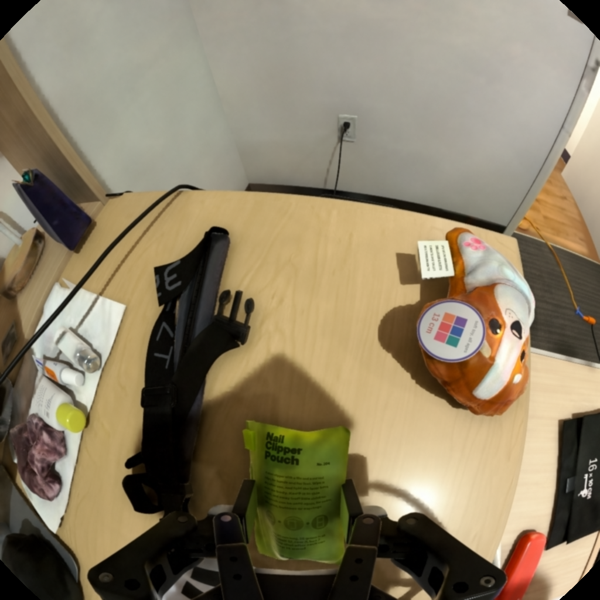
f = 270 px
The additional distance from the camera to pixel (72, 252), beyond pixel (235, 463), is 5 in.
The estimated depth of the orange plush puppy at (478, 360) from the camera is 5 in.
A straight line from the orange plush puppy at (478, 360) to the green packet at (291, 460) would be 5 in long.
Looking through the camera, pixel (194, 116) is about 30 in away.
